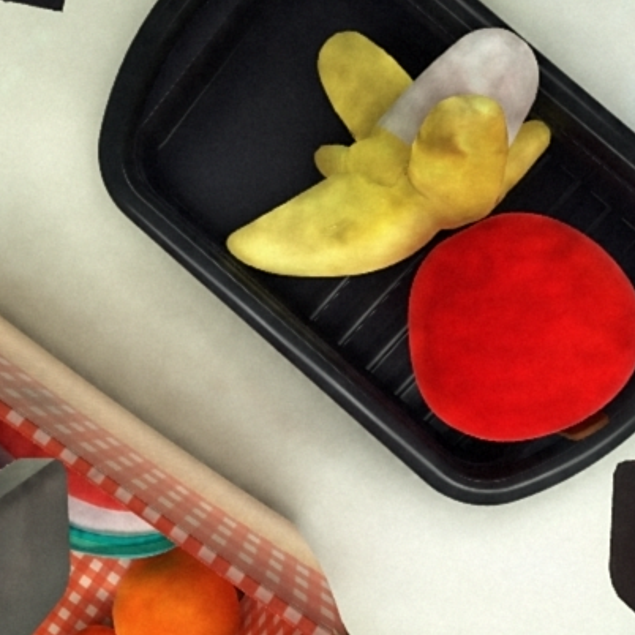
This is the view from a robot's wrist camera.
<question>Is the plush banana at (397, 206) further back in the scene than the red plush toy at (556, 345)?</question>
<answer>Yes.</answer>
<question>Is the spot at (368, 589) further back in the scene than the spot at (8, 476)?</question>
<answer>Yes.</answer>
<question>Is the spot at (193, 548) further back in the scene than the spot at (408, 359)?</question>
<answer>No.</answer>
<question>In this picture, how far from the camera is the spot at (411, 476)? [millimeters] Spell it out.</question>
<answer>Two hundred sixty-six millimetres.</answer>
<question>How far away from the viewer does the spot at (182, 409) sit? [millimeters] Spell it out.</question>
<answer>Two hundred seventy-five millimetres.</answer>
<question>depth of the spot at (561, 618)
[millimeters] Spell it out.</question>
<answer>Two hundred sixty-one millimetres.</answer>
